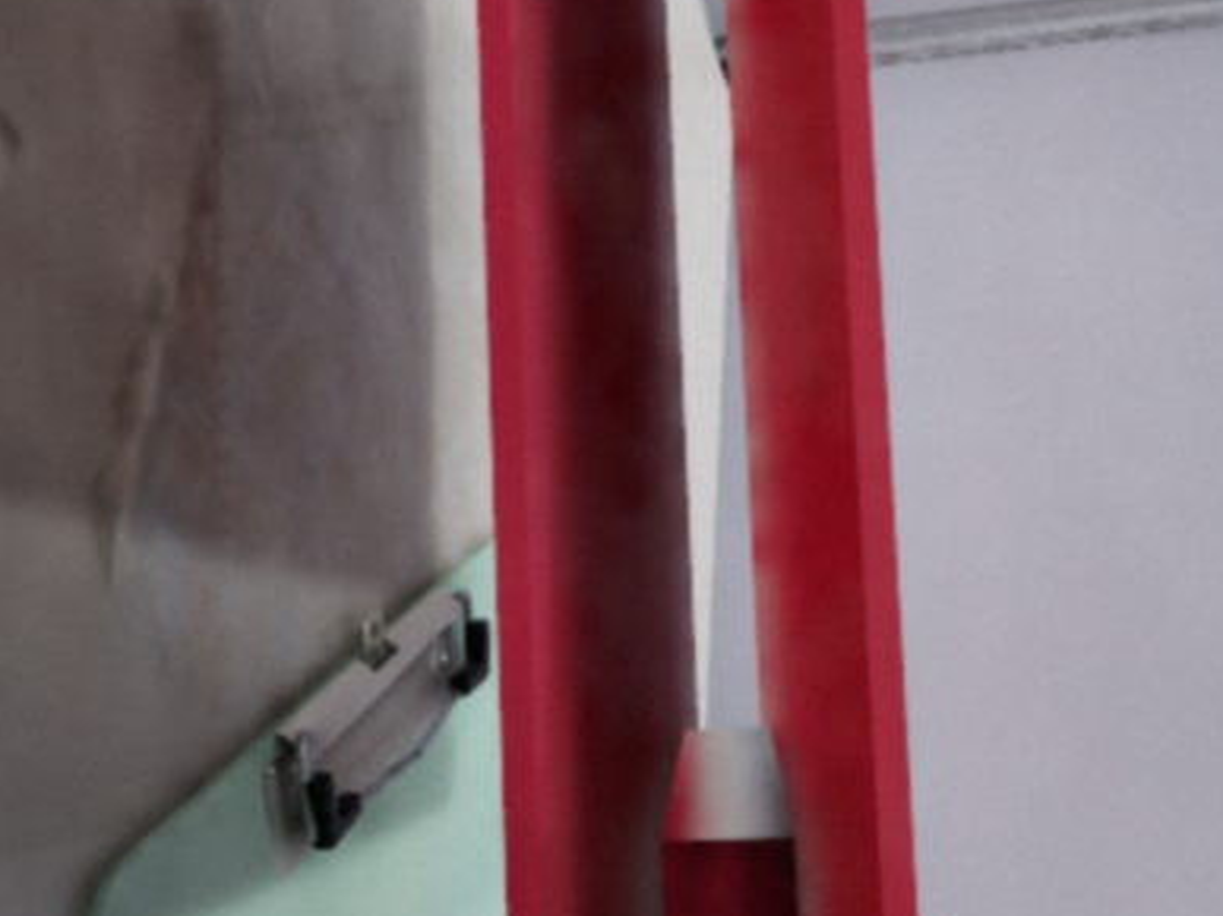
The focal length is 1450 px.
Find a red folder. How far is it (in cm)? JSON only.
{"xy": [760, 908], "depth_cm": 16.9}
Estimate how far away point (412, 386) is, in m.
0.38
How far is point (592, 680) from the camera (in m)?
0.10
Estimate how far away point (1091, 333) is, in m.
0.76
